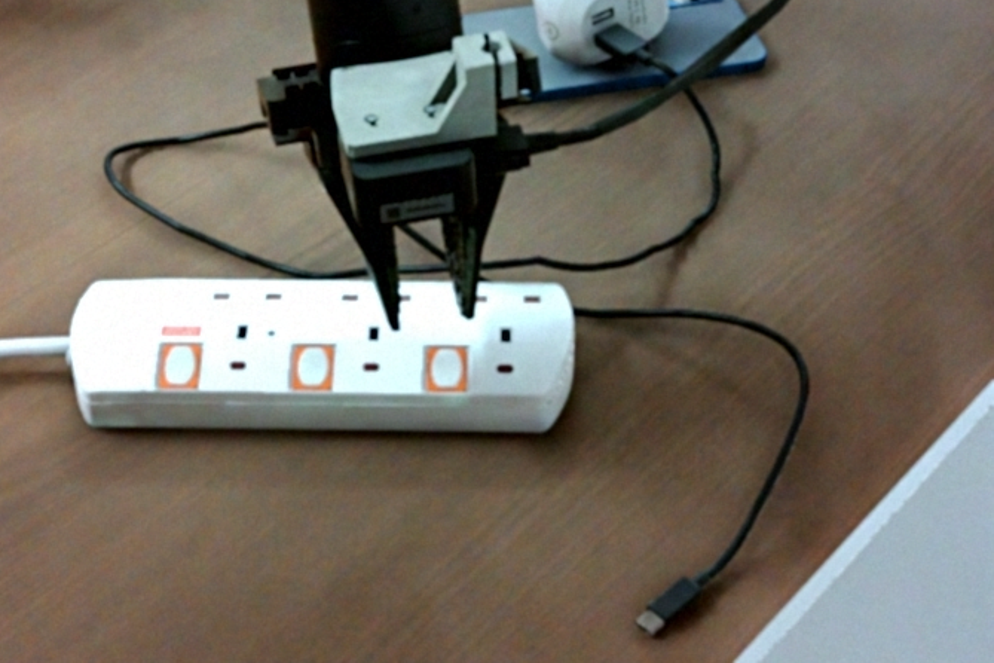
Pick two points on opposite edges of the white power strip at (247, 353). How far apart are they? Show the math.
True size ≈ 20.7 cm
Edges: (68, 351), (573, 358)
Apparent size = √((573 − 68)² + (358 − 351)²) = 505 px
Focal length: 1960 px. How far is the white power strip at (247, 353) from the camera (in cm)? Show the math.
Distance = focal length × true size / apparent size = 1960 × 20.7 / 505 = 80.3 cm
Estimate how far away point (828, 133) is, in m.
0.95
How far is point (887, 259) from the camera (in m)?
0.88
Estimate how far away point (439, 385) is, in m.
0.79
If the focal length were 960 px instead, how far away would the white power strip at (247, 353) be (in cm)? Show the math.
Distance = focal length × true size / apparent size = 960 × 20.7 / 505 = 39.4 cm
